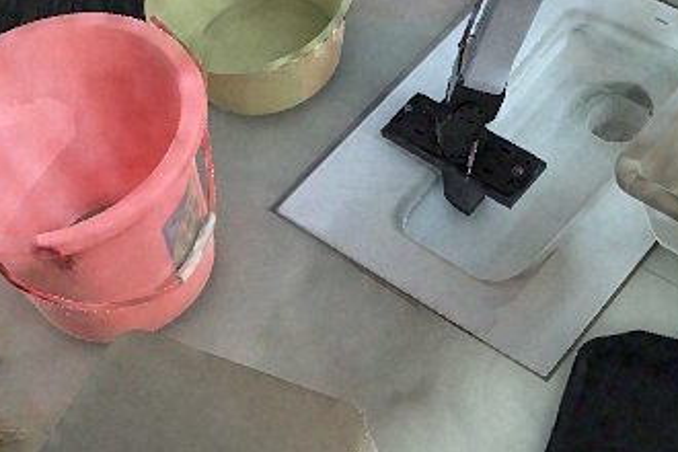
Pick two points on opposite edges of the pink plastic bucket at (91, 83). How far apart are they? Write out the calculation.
True span ≈ 37.4 cm
Edges: (44, 18), (67, 332)
Span in pixels = sqrt((67 - 44)^2 + (332 - 18)^2) = 315 px
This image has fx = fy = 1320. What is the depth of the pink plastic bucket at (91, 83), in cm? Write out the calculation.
Distance = focal length * true span / span in pixels = 1320 * 37.4 / 315 = 156.7 cm
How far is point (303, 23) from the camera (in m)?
1.891
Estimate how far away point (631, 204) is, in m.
1.663
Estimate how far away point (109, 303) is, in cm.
153.8
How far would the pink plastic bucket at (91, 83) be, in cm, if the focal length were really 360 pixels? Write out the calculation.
Distance = focal length * true span / span in pixels = 360 * 37.4 / 315 = 42.7 cm
